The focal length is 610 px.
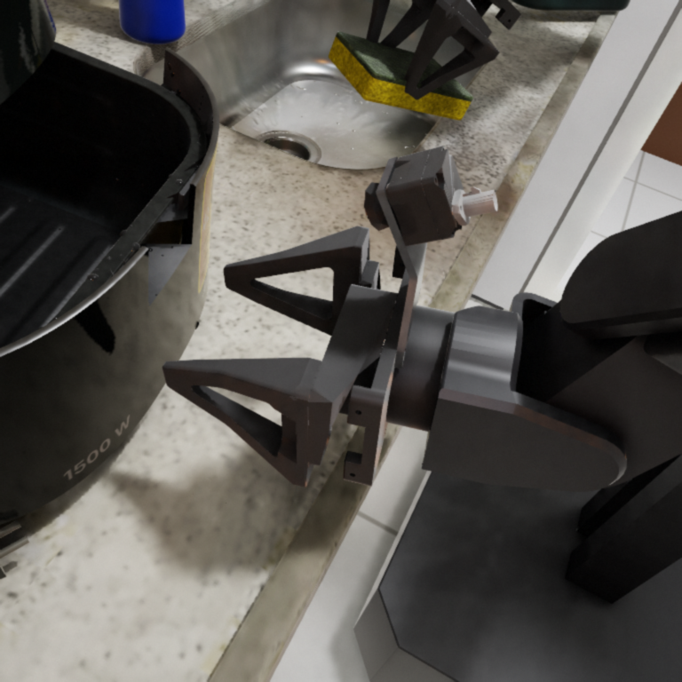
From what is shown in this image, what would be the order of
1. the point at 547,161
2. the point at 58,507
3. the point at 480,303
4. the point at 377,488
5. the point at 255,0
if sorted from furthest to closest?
the point at 480,303 > the point at 547,161 > the point at 377,488 > the point at 255,0 > the point at 58,507

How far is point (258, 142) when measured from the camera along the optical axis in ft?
1.777

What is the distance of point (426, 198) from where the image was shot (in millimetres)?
211

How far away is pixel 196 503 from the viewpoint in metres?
0.315

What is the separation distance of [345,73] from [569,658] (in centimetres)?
87.4

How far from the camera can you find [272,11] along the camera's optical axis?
81.6 centimetres

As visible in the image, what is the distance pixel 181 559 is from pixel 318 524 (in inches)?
2.67

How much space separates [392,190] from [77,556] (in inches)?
8.77

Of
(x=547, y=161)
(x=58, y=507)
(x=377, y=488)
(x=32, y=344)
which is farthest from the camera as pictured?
(x=547, y=161)

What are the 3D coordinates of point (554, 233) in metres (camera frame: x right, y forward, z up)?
(0.530, 1.520, 0.268)

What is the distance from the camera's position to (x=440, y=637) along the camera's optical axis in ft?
2.963

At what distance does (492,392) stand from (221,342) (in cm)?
20.0

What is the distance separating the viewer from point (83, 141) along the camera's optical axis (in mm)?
373

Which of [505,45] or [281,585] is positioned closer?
[281,585]

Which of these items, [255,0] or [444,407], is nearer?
[444,407]

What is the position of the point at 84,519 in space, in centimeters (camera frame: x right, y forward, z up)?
(-12.5, 30.0, -8.8)

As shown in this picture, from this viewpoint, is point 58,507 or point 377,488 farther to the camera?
point 377,488

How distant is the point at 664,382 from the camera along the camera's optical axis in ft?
0.722

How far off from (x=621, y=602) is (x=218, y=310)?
2.957 ft

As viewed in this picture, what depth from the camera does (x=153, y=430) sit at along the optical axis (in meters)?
0.339

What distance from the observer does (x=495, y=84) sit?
70.0 cm

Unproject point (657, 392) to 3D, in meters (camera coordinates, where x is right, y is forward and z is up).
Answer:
(0.116, 0.224, -0.019)

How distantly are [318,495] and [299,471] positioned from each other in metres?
0.057
